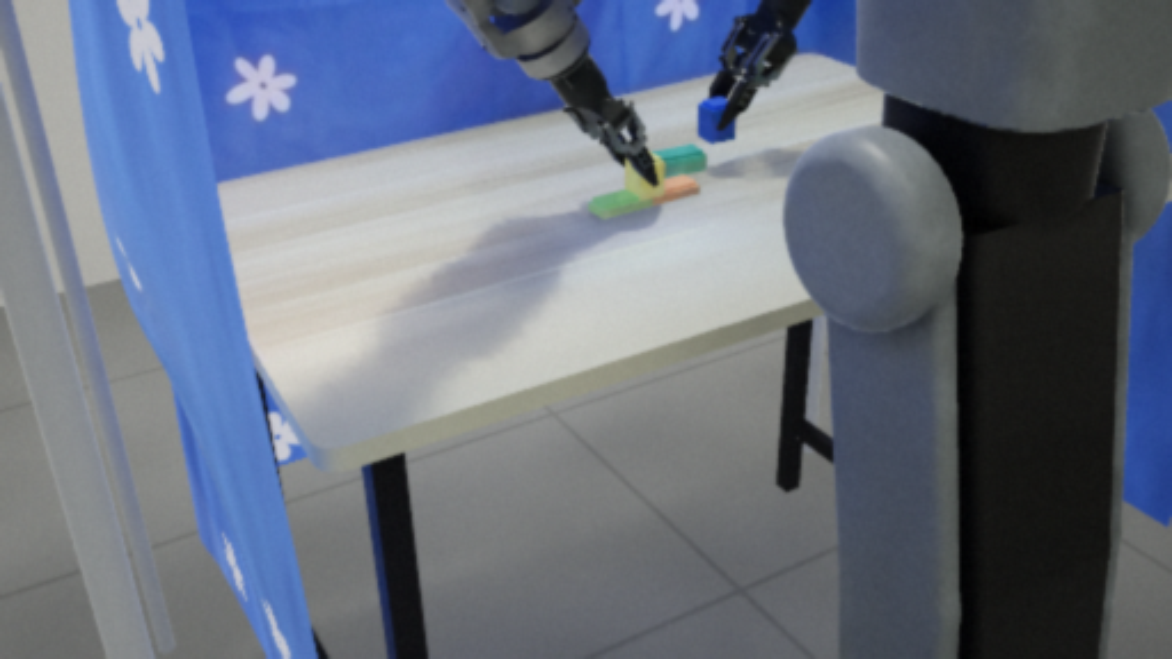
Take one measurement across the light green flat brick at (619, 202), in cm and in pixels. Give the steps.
Real size ≈ 5.5 cm
Edge pixels: (589, 210), (638, 198)
Size in the image = √((638 − 589)² + (210 − 198)²) = 50 px
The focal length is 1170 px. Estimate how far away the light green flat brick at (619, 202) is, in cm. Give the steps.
Depth = focal length × real size ÷ size in the image = 1170 × 5.5 ÷ 50 = 128.7 cm
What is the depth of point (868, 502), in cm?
90.8
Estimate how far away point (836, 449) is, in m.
0.926
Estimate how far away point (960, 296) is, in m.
0.802
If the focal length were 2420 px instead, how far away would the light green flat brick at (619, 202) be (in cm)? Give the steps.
Depth = focal length × real size ÷ size in the image = 2420 × 5.5 ÷ 50 = 266.2 cm
